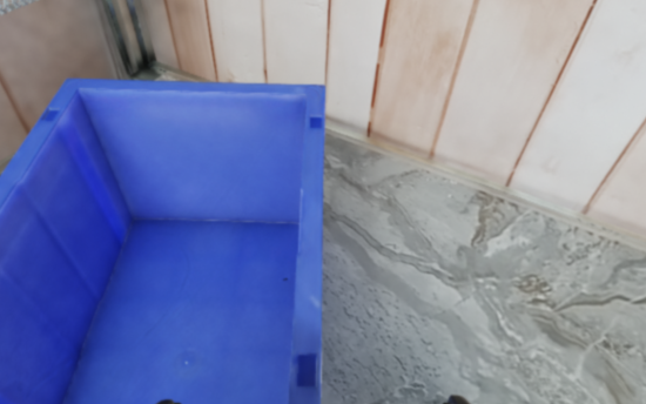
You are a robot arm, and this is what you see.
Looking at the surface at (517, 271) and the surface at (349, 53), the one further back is the surface at (349, 53).
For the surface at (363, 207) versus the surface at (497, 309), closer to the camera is the surface at (497, 309).
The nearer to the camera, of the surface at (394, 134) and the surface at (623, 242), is the surface at (623, 242).
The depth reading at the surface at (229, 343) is 27.0 centimeters.
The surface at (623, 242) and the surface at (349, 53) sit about 26.4 centimeters from each other.
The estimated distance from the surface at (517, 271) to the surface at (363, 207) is 11.9 centimeters.
